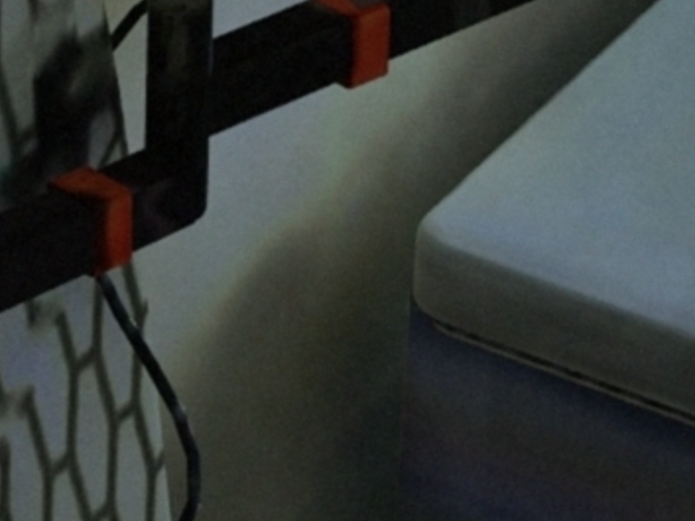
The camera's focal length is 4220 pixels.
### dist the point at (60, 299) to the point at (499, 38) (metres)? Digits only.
0.46

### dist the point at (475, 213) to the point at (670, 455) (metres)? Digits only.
0.12

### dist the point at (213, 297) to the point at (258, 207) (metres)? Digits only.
0.04

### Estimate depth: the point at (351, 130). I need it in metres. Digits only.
1.66

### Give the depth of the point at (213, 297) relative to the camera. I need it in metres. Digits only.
1.60

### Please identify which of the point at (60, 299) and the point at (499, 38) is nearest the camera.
point at (60, 299)

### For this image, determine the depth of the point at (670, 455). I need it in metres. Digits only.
1.60

